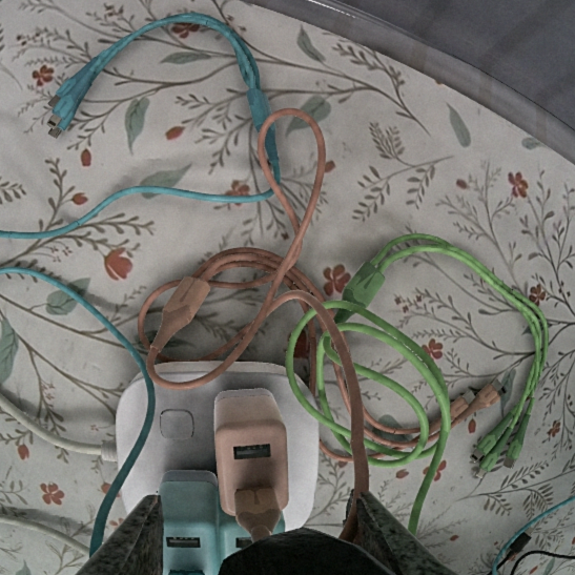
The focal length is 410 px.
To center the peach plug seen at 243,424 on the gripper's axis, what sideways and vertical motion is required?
Left by 0.3 cm, down by 1.4 cm.
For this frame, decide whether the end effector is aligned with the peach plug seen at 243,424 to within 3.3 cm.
Yes.
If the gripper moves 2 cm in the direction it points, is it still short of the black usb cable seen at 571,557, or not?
Yes.
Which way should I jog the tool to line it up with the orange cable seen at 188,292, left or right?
Left.
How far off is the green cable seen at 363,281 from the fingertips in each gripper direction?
Right by 5.6 cm, up by 1.4 cm, forward by 12.2 cm.
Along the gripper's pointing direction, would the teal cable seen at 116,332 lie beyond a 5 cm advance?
Yes.
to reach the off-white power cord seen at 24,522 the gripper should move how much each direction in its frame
Left by 13.8 cm, down by 13.5 cm, forward by 7.4 cm.
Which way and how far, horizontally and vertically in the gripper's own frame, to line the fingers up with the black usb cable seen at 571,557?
Right by 26.9 cm, down by 21.9 cm.
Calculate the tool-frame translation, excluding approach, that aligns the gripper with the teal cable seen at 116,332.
Left by 6.6 cm, down by 1.2 cm.
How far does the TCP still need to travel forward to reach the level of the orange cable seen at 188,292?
12.1 cm.
